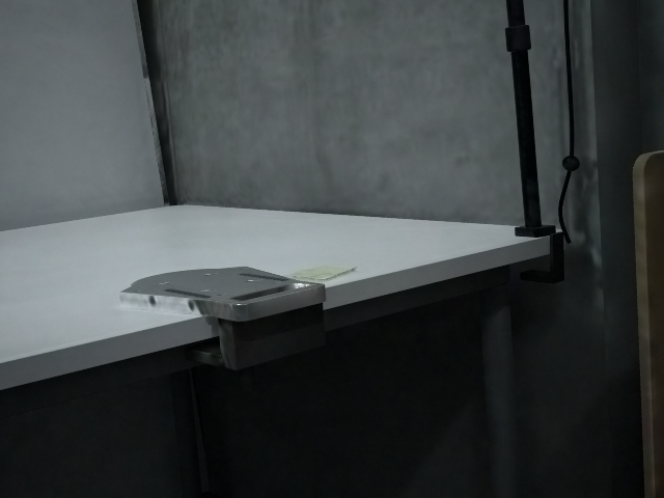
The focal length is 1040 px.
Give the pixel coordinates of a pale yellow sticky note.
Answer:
[309,271]

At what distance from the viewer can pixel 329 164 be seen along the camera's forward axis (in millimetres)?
2071

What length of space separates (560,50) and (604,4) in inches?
3.57

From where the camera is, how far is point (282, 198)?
221.4 cm

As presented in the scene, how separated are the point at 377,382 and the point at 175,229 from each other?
0.497 metres

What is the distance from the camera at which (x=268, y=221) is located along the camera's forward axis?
6.736ft

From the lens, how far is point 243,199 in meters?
2.332

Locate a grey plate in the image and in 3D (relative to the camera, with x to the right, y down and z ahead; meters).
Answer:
(245,301), at (-0.097, 0.058, 1.162)

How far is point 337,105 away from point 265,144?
0.877 ft

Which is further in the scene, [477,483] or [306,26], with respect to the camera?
[306,26]

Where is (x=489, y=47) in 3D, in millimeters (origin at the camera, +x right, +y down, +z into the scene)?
(256, -329, 1697)

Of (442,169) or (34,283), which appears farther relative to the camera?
(442,169)

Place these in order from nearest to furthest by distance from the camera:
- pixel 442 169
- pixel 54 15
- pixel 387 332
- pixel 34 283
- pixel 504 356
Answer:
pixel 34 283 < pixel 504 356 < pixel 442 169 < pixel 387 332 < pixel 54 15

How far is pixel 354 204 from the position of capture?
2031 mm

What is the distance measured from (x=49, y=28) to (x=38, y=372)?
1423mm

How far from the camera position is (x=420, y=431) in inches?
78.04

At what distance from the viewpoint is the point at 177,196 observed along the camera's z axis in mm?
2556

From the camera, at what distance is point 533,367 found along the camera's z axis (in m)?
1.732

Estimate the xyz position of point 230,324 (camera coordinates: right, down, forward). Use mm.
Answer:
(-114, 84, 1170)
